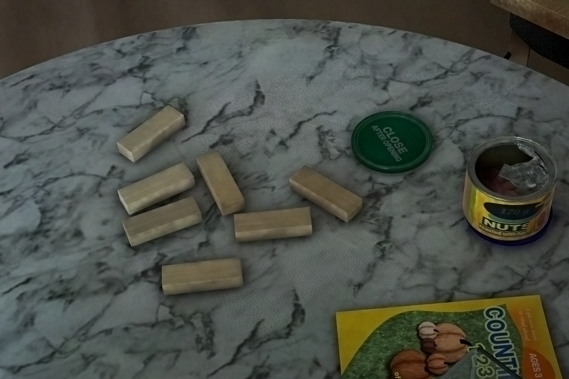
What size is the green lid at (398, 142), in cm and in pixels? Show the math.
Physical size ≈ 8.7 cm
Edges: (350, 142), (433, 142)
Apparent size = 433 − 350 = 83 px
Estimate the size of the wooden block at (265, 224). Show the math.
Physical size ≈ 7.6 cm
Edges: (234, 228), (311, 220)
Apparent size = √((311 − 234)² + (228 − 220)²) = 77 px
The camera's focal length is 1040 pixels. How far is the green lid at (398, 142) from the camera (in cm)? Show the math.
Depth = focal length × physical size ÷ apparent size = 1040 × 8.7 ÷ 83 = 109.0 cm
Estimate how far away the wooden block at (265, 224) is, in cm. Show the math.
Depth = focal length × physical size ÷ apparent size = 1040 × 7.6 ÷ 77 = 102.6 cm
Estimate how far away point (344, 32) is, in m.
1.233
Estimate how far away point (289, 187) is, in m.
1.079
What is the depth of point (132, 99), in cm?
117.9
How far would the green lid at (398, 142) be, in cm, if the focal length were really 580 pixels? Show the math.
Depth = focal length × physical size ÷ apparent size = 580 × 8.7 ÷ 83 = 60.8 cm
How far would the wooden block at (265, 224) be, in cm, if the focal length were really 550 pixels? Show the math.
Depth = focal length × physical size ÷ apparent size = 550 × 7.6 ÷ 77 = 54.3 cm
